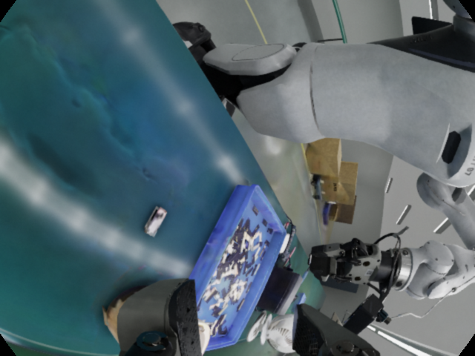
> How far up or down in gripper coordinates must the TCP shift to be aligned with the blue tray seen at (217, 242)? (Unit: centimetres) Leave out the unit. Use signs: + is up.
-1.2
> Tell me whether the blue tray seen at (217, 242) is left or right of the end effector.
left
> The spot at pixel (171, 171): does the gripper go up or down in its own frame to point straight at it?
up
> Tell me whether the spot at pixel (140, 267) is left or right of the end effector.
left
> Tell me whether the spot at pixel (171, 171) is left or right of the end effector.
left
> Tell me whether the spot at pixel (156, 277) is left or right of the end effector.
left
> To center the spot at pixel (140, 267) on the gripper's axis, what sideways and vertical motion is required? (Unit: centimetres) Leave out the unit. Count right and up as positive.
(-13.3, -3.3)
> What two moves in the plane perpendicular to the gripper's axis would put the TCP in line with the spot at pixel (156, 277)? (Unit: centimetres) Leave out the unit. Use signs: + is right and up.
(-12.0, -5.6)
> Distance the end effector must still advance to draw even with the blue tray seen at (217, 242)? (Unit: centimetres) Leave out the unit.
22.6
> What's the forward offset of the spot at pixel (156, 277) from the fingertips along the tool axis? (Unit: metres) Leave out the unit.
0.161
